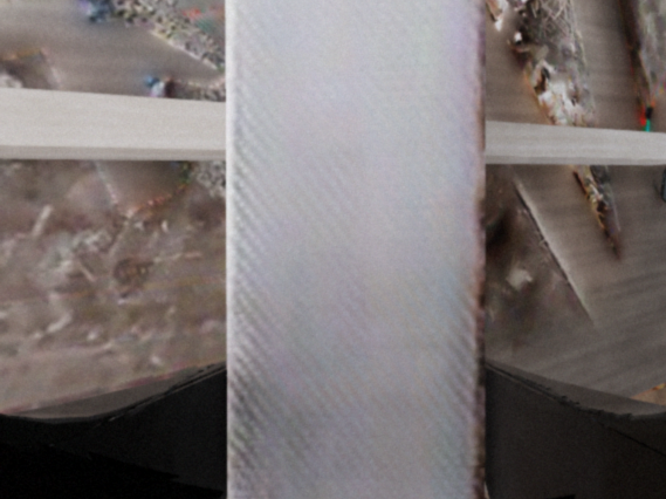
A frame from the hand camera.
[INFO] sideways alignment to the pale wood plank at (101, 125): 12 cm to the left.
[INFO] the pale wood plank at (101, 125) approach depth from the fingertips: 12 cm.
